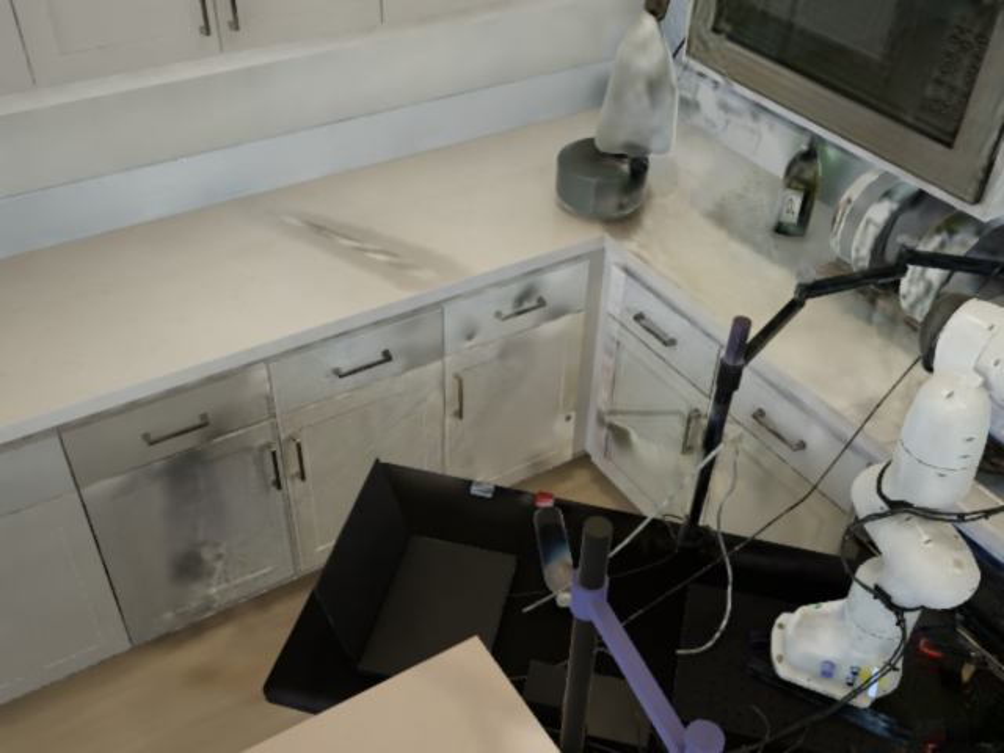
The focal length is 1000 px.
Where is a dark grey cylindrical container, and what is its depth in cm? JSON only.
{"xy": [590, 182], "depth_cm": 260.5}
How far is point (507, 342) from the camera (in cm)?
270.6
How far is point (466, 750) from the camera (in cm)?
148.9
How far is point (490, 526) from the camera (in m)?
2.054
